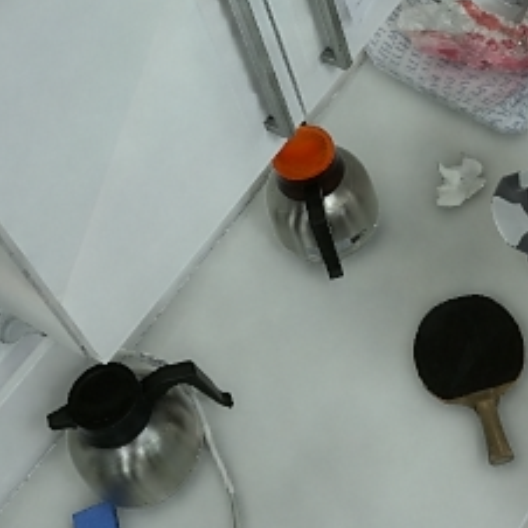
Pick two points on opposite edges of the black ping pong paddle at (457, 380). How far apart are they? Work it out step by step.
Actual size ≈ 12.9 cm
Edge pixels: (420, 380), (516, 380)
Size in the image = 516 - 420 = 96 px
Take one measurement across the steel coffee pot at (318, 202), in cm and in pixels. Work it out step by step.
Actual size ≈ 15.8 cm
Edge pixels: (276, 235), (378, 195)
Size in the image = √((378 - 276)² + (235 - 195)²) = 110 px
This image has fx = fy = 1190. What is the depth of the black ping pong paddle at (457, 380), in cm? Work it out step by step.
Distance from the camera = focal length × actual size / size in the image = 1190 × 12.9 / 96 = 159.9 cm
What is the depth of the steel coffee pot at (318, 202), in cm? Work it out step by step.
Distance from the camera = focal length × actual size / size in the image = 1190 × 15.8 / 110 = 170.9 cm
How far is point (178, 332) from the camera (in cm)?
172.5
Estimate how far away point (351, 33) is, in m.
1.345
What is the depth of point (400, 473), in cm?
154.1
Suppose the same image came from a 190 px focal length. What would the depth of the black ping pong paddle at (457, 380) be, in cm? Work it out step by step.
Distance from the camera = focal length × actual size / size in the image = 190 × 12.9 / 96 = 25.5 cm
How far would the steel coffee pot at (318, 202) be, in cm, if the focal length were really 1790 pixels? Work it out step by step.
Distance from the camera = focal length × actual size / size in the image = 1790 × 15.8 / 110 = 257.1 cm
